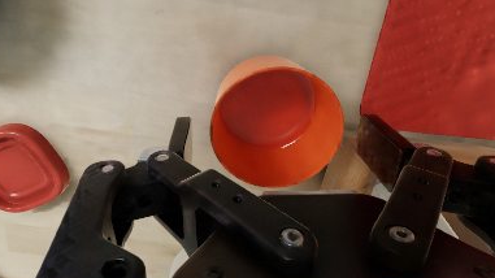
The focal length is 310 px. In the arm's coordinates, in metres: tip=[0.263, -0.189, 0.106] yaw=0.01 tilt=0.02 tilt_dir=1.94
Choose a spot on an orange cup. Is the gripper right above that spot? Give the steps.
Orange cup: at (281, 135)
Going straight down, the gripper lands at: (261, 100)
Offset right in the picture ≈ 0.016 m
Offset up in the picture ≈ -0.026 m
Picture right, in the arm's axes = (cos(yaw), sin(yaw)) = (cos(0.01), sin(0.01)) = (1.000, 0.010)
Picture up, in the arm's axes = (-sin(yaw), cos(yaw)) = (-0.010, 1.000)
Move = offset right × picture right + offset up × picture up = 0.016 × (1.000, 0.010) + (-0.026) × (-0.010, 1.000) = (0.016, -0.026) m
Goal = tip + move = (0.263, -0.189) + (0.016, -0.026) = (0.279, -0.215) m
Distance to move = √(0.016² + (-0.026)²) = 0.031 m
Lined up (within 0.02 m)? 0.031 ≥ 0.02, so no
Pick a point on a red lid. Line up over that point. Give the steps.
Red lid: at (26, 160)
Going straight down, the gripper lands at: (261, 100)
Offset right in the picture ≈ -0.170 m
Offset up in the picture ≈ -0.048 m
Picture right, in the arm's axes = (cos(yaw), sin(yaw)) = (cos(0.01), sin(0.01)) = (1.000, 0.010)
Picture up, in the arm's axes = (-sin(yaw), cos(yaw)) = (-0.010, 1.000)
Move = offset right × picture right + offset up × picture up = -0.170 × (1.000, 0.010) + (-0.048) × (-0.010, 1.000) = (-0.170, -0.050) m
Goal = tip + move = (0.263, -0.189) + (-0.170, -0.050) = (0.093, -0.239) m
Distance to move = √((-0.170)² + (-0.050)²) = 0.177 m
Lined up to begin with (within 0.02 m)? 0.177 ≥ 0.02, so no
